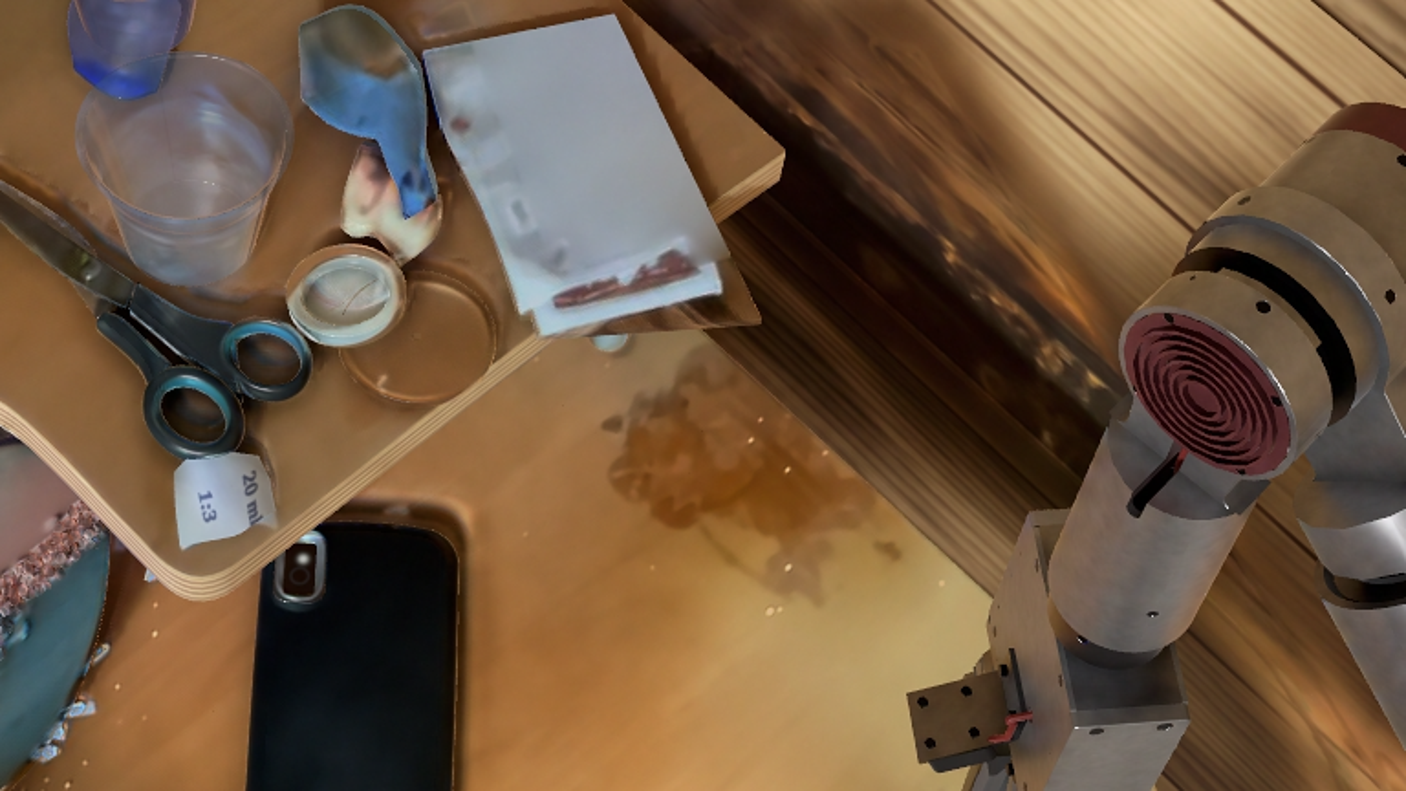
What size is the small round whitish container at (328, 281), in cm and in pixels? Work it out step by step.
Physical size ≈ 4.5 cm
Edges: (285, 295), (405, 295)
Apparent size = 405 - 285 = 120 px
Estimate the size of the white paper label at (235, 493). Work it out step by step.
Physical size ≈ 3.5 cm
Edges: (175, 504), (270, 487)
Apparent size = sqrt((270 - 175)^2 + (504 - 487)^2) = 97 px
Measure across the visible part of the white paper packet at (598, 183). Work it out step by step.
Physical size ≈ 8.6 cm
Edges: (488, 229), (680, 149)
Apparent size = sqrt((680 - 488)^2 + (229 - 149)^2) = 208 px
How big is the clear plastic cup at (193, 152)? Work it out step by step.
Physical size ≈ 8.4 cm
Edges: (143, 56), (248, 256)
Apparent size = sqrt((248 - 143)^2 + (256 - 56)^2) = 226 px
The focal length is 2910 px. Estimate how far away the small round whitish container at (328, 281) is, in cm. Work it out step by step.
Distance = focal length * physical size / apparent size = 2910 * 4.5 / 120 = 109.1 cm
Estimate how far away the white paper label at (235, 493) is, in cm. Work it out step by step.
Distance = focal length * physical size / apparent size = 2910 * 3.5 / 97 = 105.0 cm
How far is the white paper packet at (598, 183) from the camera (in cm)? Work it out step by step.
Distance = focal length * physical size / apparent size = 2910 * 8.6 / 208 = 120.3 cm
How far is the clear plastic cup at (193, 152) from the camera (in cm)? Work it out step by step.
Distance = focal length * physical size / apparent size = 2910 * 8.4 / 226 = 108.2 cm
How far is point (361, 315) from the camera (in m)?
1.10
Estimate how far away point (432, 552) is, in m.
1.22
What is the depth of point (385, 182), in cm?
112.5
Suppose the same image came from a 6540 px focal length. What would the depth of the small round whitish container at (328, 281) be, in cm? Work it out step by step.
Distance = focal length * physical size / apparent size = 6540 * 4.5 / 120 = 245.2 cm
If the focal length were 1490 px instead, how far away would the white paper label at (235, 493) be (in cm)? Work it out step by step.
Distance = focal length * physical size / apparent size = 1490 * 3.5 / 97 = 53.8 cm
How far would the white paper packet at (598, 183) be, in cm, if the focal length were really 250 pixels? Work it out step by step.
Distance = focal length * physical size / apparent size = 250 * 8.6 / 208 = 10.3 cm
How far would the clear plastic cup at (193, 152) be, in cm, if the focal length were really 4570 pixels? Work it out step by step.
Distance = focal length * physical size / apparent size = 4570 * 8.4 / 226 = 169.9 cm
